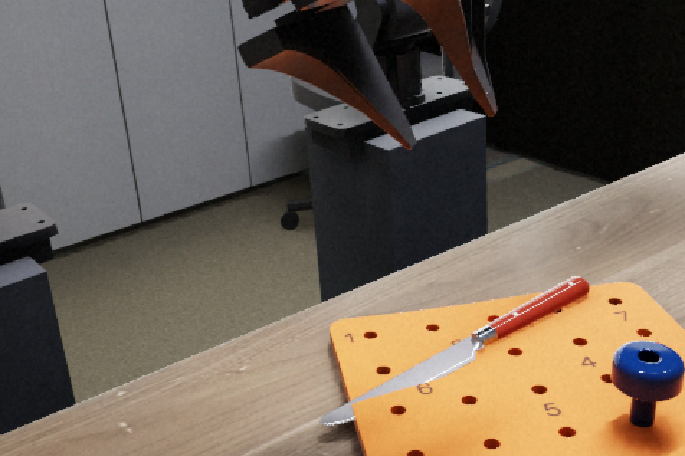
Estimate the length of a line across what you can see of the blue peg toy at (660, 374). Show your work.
True span ≈ 3.3 cm
Endpoints: (621, 392), (683, 364)
Span in pixels = √((683 − 621)² + (392 − 364)²) = 68 px
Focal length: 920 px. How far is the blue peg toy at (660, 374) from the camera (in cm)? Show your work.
Depth = focal length × true span ÷ span in pixels = 920 × 3.3 ÷ 68 = 44.6 cm
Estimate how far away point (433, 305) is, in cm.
62.0
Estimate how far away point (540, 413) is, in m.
0.485
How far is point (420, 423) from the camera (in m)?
0.486
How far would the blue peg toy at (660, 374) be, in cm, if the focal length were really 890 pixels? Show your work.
Depth = focal length × true span ÷ span in pixels = 890 × 3.3 ÷ 68 = 43.2 cm
